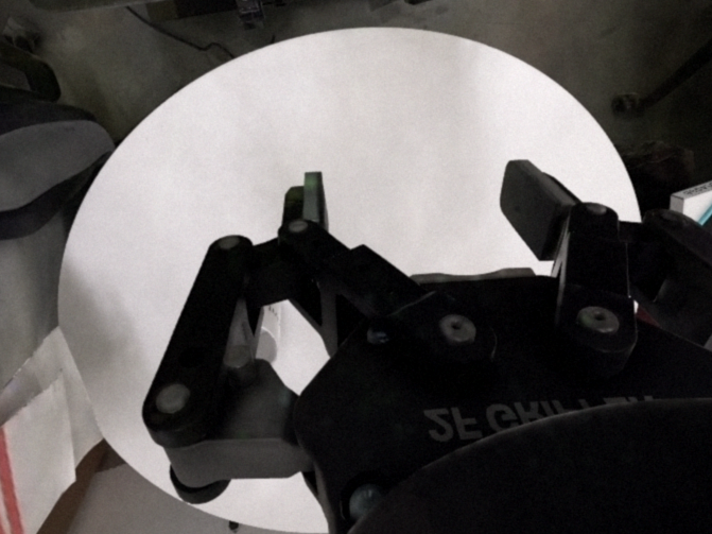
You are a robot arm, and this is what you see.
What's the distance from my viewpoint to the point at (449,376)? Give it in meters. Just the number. 0.074
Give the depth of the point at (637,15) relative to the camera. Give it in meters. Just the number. 1.232
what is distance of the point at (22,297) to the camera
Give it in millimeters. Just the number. 521
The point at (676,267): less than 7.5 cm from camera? No
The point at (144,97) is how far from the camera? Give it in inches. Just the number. 43.9
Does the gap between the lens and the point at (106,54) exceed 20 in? Yes
